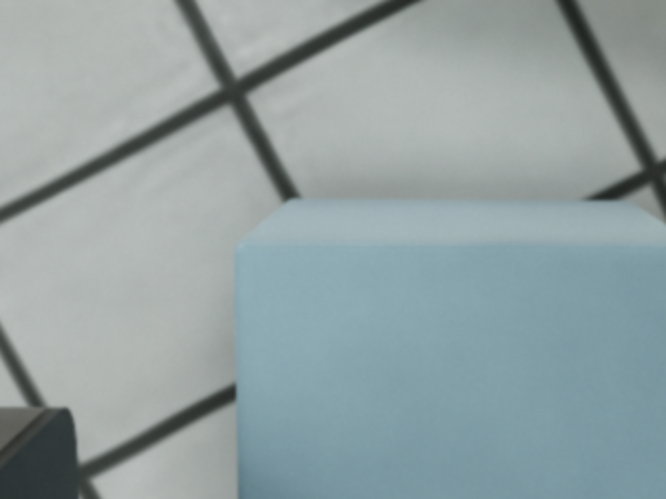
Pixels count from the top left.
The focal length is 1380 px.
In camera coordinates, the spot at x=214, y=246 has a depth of 19.8 centimetres.
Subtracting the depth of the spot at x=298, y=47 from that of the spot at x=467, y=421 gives -4.6 centimetres.
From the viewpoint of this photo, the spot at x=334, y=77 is 19.4 centimetres away.
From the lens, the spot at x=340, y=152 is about 19.5 centimetres away.
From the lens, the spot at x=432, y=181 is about 19.5 centimetres away.
